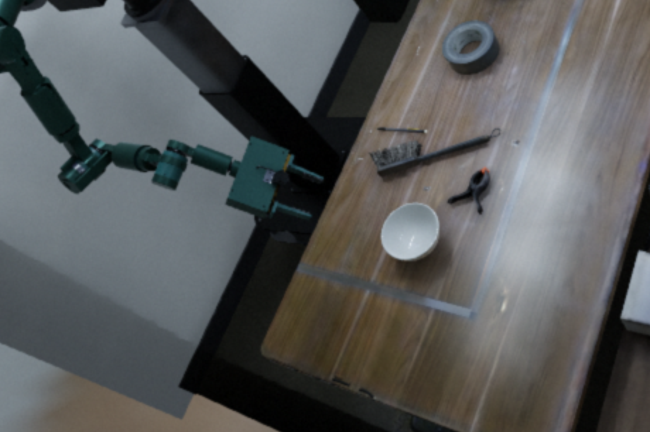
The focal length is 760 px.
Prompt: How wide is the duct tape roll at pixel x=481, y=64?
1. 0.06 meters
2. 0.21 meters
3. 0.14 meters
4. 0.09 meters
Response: 3

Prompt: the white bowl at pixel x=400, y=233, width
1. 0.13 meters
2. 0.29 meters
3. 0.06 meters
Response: 1

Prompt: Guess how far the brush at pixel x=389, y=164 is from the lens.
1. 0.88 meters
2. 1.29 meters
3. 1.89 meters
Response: 3

